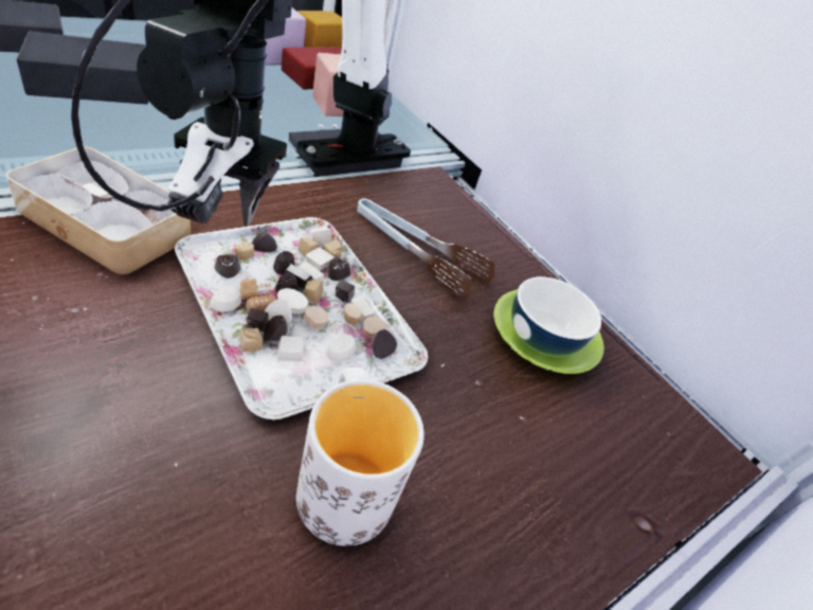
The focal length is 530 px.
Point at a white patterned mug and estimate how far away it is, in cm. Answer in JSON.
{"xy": [363, 463], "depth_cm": 51.1}
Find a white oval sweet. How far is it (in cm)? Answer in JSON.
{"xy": [341, 344], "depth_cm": 60.2}
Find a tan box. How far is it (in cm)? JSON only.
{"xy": [108, 254], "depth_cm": 60.8}
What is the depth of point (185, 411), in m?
0.518
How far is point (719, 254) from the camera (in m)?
0.684
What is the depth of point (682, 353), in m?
0.756
